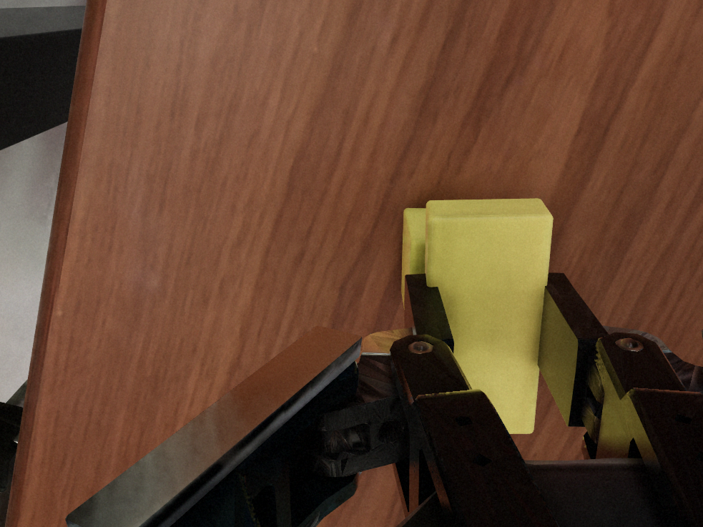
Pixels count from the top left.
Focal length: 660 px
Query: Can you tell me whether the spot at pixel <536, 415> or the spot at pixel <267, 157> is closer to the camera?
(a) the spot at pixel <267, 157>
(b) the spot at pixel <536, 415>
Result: a
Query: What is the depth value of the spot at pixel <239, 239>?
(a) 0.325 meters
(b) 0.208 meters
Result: b
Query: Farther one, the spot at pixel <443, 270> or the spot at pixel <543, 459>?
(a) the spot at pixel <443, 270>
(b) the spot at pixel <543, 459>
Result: b
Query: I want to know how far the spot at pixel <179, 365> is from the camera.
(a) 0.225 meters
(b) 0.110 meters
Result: a
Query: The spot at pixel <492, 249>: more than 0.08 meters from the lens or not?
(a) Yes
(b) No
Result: a
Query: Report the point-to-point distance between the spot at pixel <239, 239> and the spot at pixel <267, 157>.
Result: 0.028 meters
